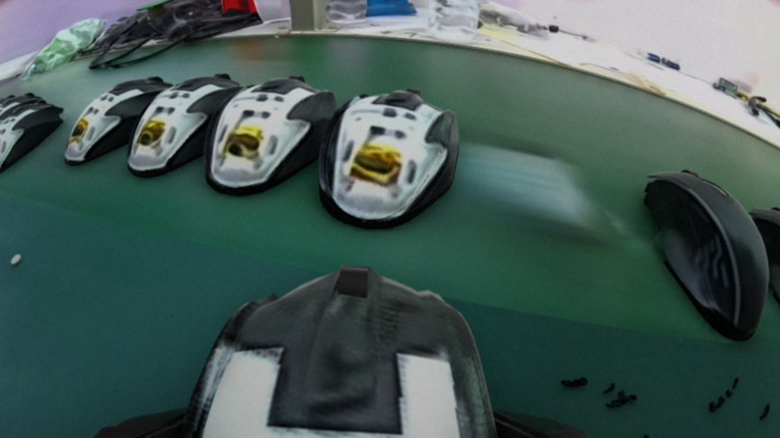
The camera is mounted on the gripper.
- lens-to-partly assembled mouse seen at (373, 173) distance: 172mm
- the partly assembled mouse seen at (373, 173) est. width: 74mm
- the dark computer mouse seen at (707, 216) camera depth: 132mm
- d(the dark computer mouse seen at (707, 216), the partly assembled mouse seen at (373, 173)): 174mm
